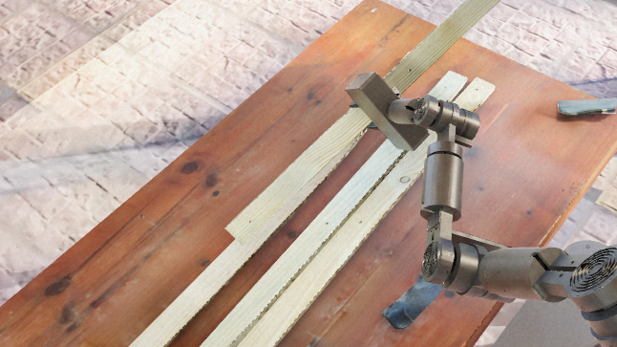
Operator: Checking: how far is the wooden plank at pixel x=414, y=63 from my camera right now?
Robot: approx. 5 feet
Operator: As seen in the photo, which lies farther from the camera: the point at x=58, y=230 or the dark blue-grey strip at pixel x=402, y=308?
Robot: the point at x=58, y=230
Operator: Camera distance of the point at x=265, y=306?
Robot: approx. 5 feet
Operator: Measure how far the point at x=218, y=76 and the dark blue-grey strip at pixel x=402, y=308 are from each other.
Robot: approx. 6 feet
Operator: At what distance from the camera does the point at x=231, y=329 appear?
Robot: approx. 5 feet
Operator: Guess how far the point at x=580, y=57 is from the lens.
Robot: approx. 9 feet
